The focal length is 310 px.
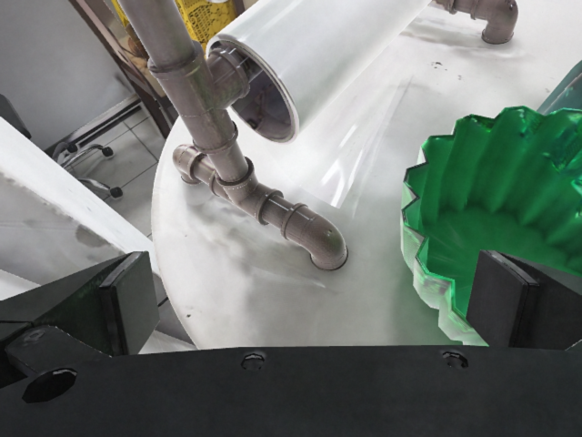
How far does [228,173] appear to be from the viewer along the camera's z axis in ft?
0.809

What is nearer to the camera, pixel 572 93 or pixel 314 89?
pixel 314 89

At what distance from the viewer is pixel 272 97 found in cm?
28.5

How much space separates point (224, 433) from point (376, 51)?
0.288 metres

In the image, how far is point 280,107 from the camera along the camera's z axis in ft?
0.929

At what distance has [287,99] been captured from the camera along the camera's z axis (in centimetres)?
20.8

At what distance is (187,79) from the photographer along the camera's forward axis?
0.176 metres

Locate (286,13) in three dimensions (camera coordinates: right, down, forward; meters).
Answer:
(-0.003, -0.134, 0.205)

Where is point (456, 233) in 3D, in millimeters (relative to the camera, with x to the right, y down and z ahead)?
(136, 12, 257)

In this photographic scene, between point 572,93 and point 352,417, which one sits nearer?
point 352,417

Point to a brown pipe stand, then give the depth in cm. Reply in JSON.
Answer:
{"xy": [207, 158], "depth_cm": 30.4}

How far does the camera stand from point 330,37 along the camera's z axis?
0.700 feet

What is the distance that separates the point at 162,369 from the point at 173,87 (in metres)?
0.177

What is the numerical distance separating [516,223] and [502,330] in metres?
0.201

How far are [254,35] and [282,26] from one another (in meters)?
0.020

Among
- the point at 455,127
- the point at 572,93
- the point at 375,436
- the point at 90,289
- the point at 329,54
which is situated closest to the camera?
the point at 375,436

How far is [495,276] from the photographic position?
9.5 centimetres

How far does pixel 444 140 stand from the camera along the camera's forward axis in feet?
0.639
